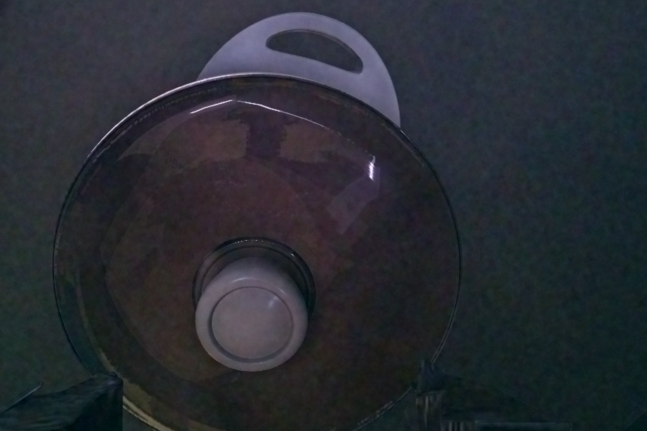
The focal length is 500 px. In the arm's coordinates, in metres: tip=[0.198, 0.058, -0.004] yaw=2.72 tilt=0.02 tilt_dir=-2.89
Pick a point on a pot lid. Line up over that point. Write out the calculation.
Pot lid: at (209, 274)
Going straight down, the gripper lands at: (269, 323)
Error right in the image ≈ -0.015 m
Error up in the image ≈ 0.005 m
Image right, in the arm's axes = (cos(yaw), sin(yaw)) = (cos(2.72), sin(2.72)) = (-0.912, 0.409)
Image up, in the arm's axes = (-sin(yaw), cos(yaw)) = (-0.409, -0.912)
Move = error right × image right + error up × image up = -0.015 × (-0.912, 0.409) + 0.005 × (-0.409, -0.912) = (0.012, -0.011) m
Goal = tip + move = (0.198, 0.058) + (0.012, -0.011) = (0.210, 0.047) m
Length of the move = √(0.012² + (-0.011)²) = 0.016 m
Lined up to begin with (within 0.02 m)? 0.016 < 0.02, so yes
